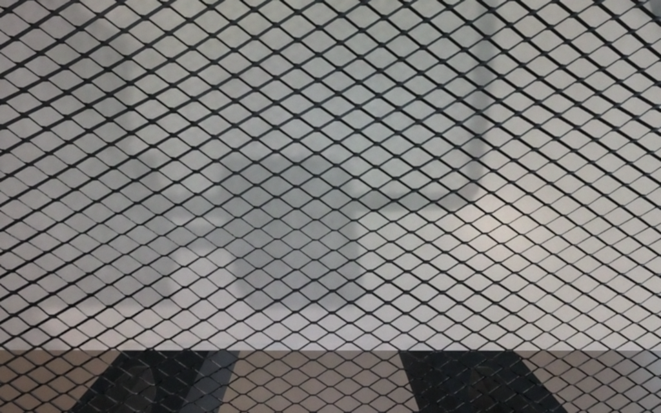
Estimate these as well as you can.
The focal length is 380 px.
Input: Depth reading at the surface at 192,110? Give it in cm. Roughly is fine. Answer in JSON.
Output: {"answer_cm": 15}
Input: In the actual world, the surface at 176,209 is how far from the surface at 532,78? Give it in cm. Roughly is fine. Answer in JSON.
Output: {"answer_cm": 16}
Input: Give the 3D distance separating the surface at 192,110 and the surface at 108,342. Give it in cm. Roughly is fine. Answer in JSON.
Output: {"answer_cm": 11}
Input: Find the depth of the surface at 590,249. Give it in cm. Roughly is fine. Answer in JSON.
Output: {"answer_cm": 17}
